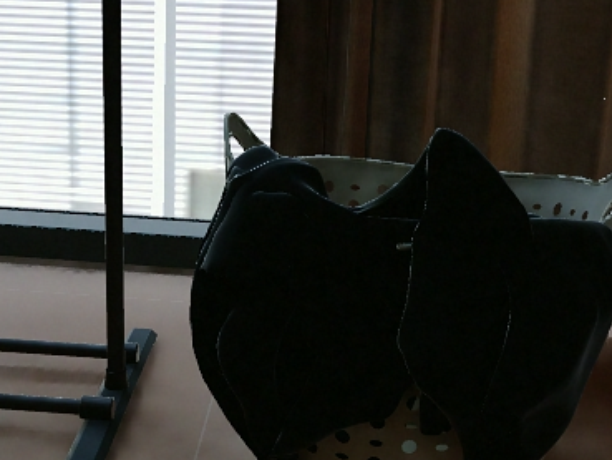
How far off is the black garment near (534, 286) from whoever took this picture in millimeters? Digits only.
792
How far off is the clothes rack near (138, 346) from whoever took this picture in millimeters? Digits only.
1263
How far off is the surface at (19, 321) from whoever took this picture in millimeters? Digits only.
1409
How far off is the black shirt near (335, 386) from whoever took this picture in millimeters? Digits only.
866
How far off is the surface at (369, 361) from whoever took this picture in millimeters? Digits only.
863
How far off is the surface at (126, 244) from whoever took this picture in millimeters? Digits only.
1634
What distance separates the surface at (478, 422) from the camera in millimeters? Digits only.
782
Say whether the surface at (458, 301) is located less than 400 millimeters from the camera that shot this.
No.
